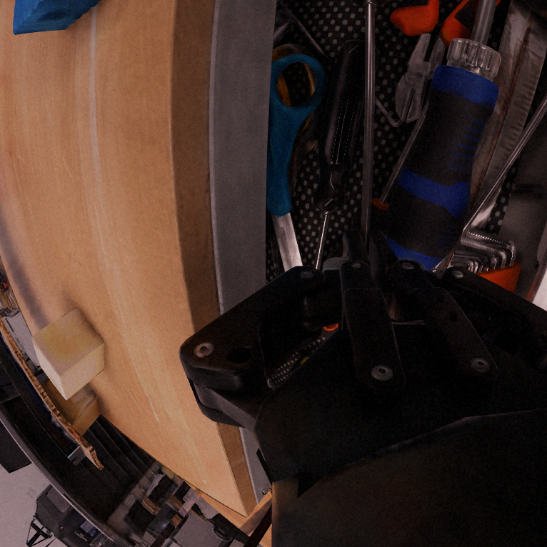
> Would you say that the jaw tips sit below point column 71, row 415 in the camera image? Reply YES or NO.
NO
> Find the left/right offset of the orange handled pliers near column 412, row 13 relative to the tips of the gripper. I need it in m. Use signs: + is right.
+0.028
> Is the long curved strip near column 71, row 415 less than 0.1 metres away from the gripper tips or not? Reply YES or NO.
NO
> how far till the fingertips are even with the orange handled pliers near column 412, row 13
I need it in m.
0.026
